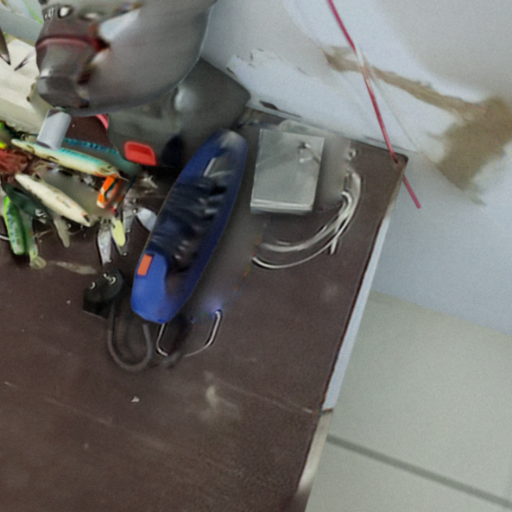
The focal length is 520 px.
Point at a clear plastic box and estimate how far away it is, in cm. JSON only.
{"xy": [275, 180], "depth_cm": 53.7}
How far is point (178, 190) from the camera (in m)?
0.51
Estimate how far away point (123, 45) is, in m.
0.37
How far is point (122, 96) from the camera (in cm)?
37.7
